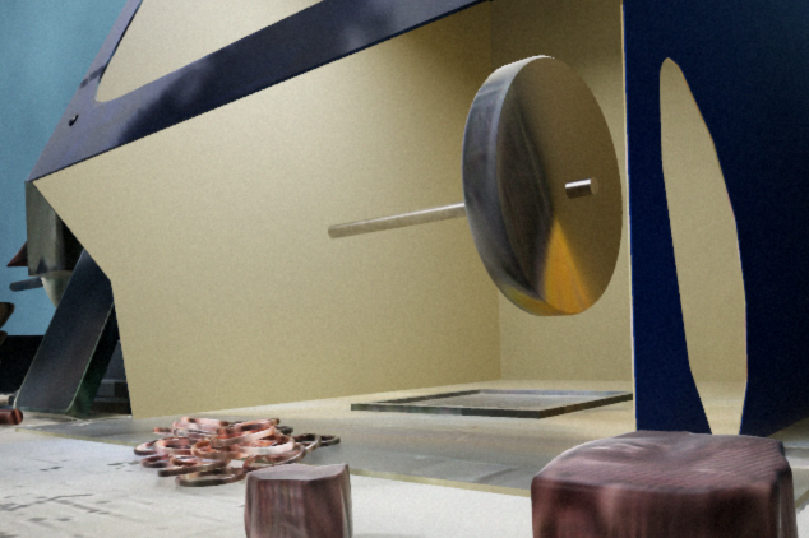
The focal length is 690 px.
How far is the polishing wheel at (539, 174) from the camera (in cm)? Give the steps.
Real size ≈ 13.6 cm
Edges: (523, 60), (560, 316)
Apparent size = √((560 − 523)² + (316 − 60)²) = 259 px
Depth = focal length × real size / apparent size = 690 × 13.6 / 259 = 36.2 cm
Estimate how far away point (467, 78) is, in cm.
65.0
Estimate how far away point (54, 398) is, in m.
0.422
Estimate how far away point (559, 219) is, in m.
0.382
